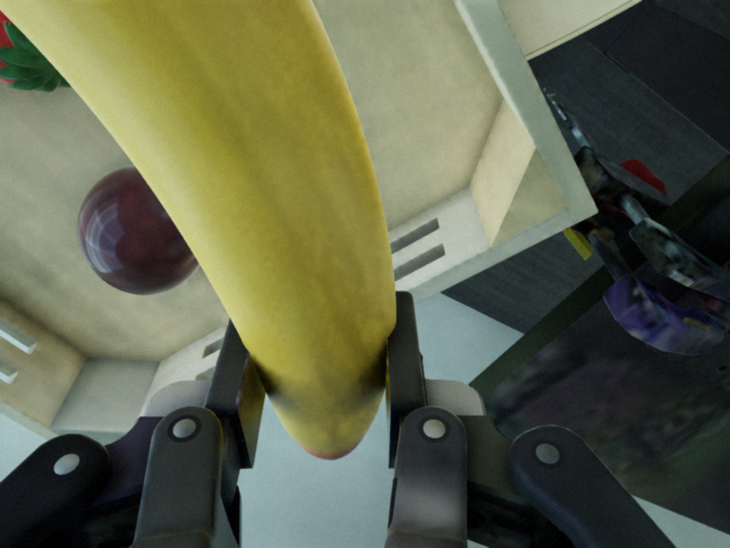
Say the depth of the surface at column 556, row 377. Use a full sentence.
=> Looking through the camera, the surface at column 556, row 377 is about 38.4 cm away.
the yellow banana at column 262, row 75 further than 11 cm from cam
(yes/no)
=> no
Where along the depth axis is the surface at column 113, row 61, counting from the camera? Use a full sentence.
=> As far as I can tell, the surface at column 113, row 61 is 6.7 cm from the camera.
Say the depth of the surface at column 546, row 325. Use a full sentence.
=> Along the camera's viewing axis, the surface at column 546, row 325 is 37.2 cm out.
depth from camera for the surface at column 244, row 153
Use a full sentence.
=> Seen from the camera, the surface at column 244, row 153 lies at a depth of 7.5 cm.
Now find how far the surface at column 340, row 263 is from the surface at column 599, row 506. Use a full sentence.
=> The direct distance between the surface at column 599, row 506 and the surface at column 340, row 263 works out to 5.7 cm.
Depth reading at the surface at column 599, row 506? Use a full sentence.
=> The camera depth at the surface at column 599, row 506 is 8.2 cm.
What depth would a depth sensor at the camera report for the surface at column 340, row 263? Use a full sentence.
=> The surface at column 340, row 263 has a depth from the camera of 9.3 cm.
